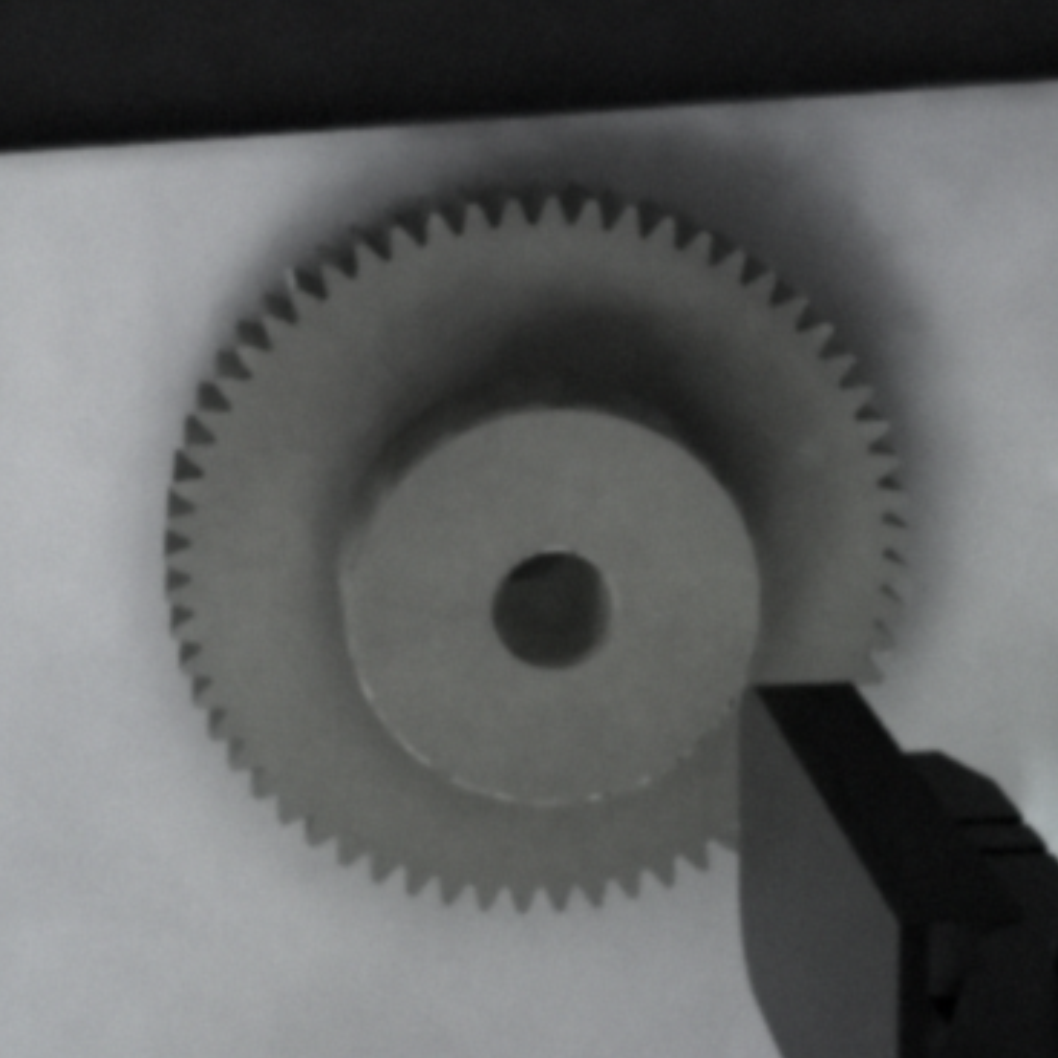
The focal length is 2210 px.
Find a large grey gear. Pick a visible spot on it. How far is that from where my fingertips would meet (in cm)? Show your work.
Where the fingertips would meet: at (299, 843), depth: about 15.0 cm
Large grey gear: at (601, 713), depth: about 17.7 cm
Ahead = object depth - fingertip depth = 17.7 - 15.0 = 2.7 cm
Right of the fingertips: about 2.5 cm
Down from the fingertips: about -0.3 cm
Distance = sqrt(ahead^2 + right^2 + down^2) = sqrt(2.7^2 + 2.5^2 + (-0.3)^2) = 3.7 cm
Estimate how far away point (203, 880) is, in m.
0.201
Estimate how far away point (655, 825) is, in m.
0.190
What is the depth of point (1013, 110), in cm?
18.9
